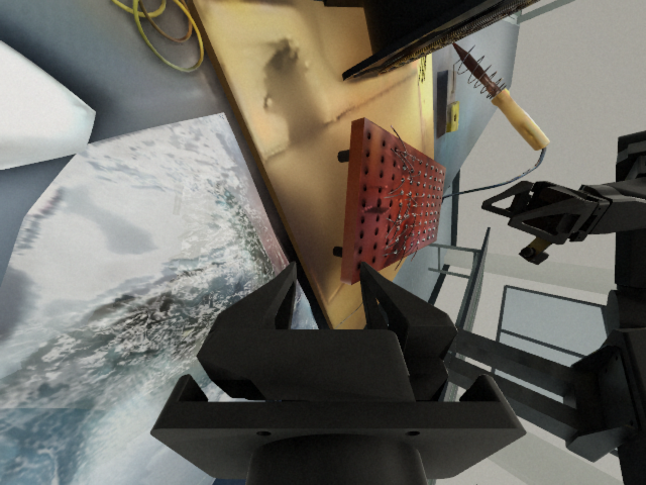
The left/right gap between the gripper fingers and the red perforated board at pixel x=399, y=199 measures 0.091 m right.
The gap between the jaw tips and the point at x=206, y=113 is about 0.132 m.
The point at x=146, y=25 is located 0.171 m from the end effector's fingertips.
Along the tool axis, the red perforated board at pixel x=399, y=199 sits beyond the tool tip by 0.122 m.
